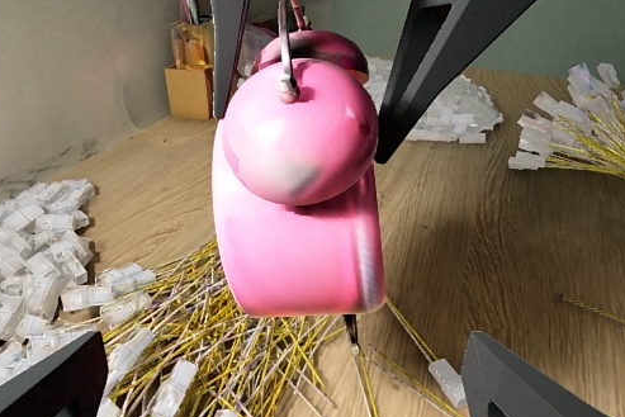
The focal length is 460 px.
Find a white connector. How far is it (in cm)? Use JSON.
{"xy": [118, 355], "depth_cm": 24.1}
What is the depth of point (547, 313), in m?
0.316
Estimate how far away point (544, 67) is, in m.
1.021
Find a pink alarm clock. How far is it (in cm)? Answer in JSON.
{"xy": [284, 110], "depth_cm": 12.9}
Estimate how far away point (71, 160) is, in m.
0.502
